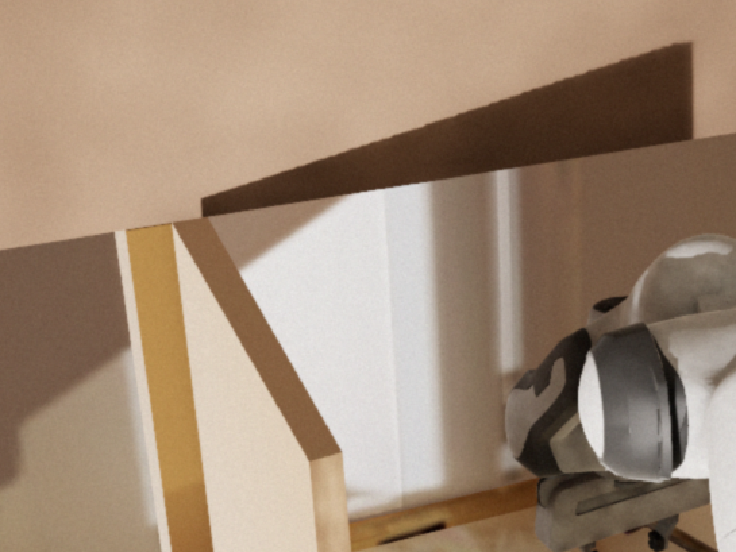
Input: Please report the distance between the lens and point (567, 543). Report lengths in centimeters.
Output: 140.7 cm
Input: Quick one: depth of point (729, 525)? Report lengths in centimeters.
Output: 77.3 cm
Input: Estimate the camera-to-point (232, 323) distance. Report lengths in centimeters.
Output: 82.4 cm
